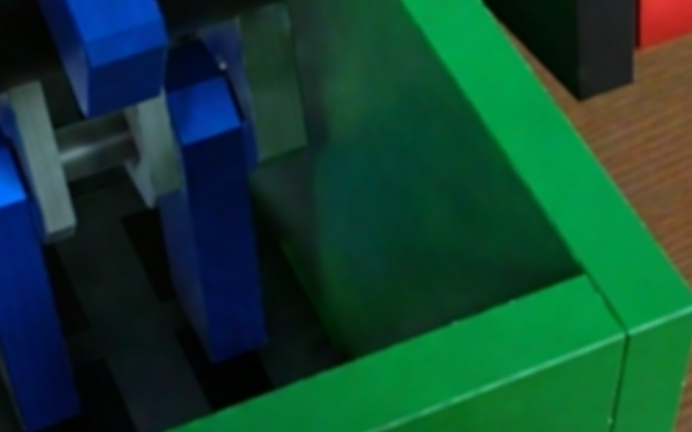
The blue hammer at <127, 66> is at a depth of 7 inches.
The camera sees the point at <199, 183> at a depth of 9 inches.
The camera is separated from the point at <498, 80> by 7 inches.
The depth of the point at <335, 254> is 10 inches.
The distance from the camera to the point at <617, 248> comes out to 7 inches.
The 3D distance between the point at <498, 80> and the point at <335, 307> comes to 4 inches.
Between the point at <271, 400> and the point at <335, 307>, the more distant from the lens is the point at <335, 307>.
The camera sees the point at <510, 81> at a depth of 7 inches.
